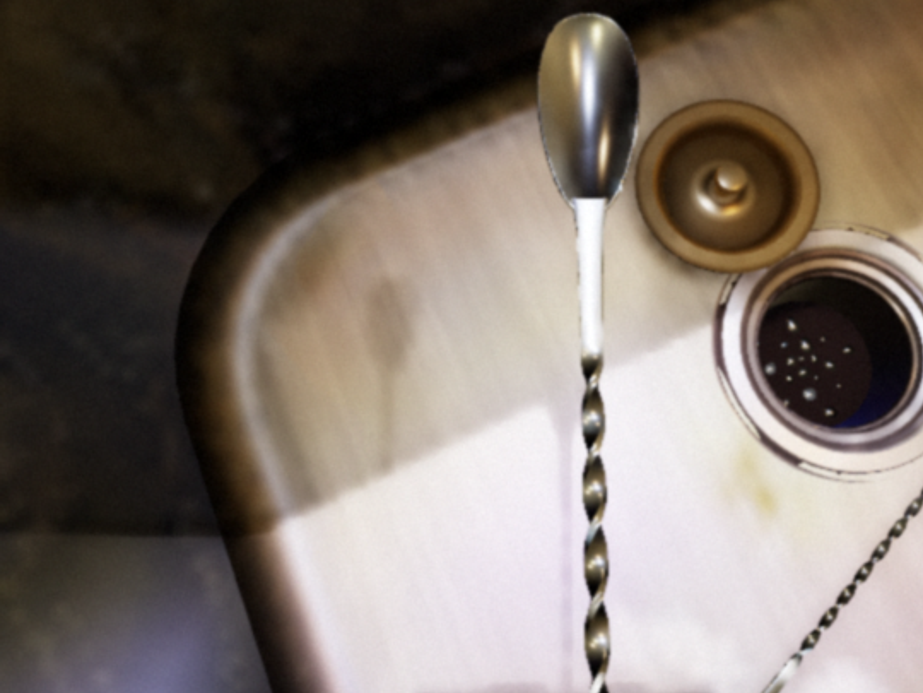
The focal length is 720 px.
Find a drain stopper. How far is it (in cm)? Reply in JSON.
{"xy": [746, 183], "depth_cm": 32.5}
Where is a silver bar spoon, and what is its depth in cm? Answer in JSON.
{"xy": [595, 100], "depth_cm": 14.0}
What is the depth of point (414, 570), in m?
0.29
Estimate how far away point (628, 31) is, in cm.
33.9
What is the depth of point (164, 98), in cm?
24.4
